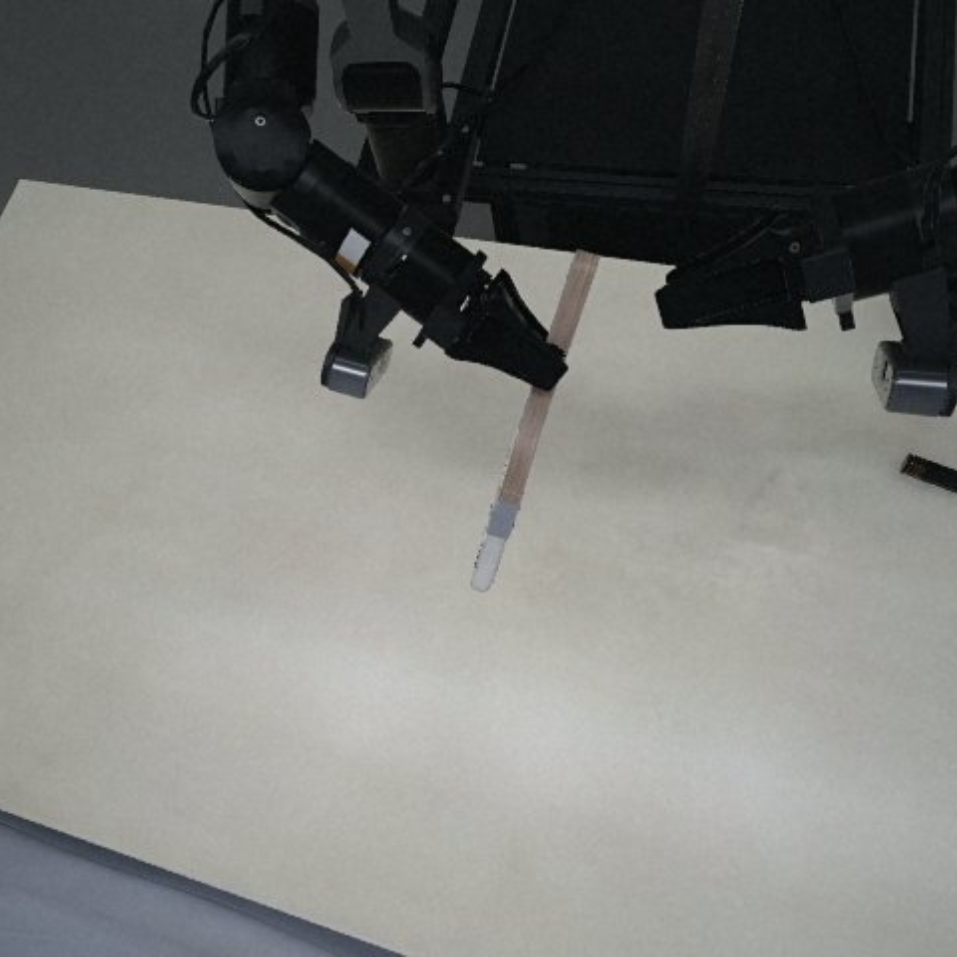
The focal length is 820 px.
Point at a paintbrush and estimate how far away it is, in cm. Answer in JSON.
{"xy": [525, 441], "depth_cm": 55.2}
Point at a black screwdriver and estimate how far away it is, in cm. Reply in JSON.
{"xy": [940, 473], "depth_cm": 72.0}
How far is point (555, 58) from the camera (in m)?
0.998
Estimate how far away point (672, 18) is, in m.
0.989
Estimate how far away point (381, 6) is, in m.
0.705
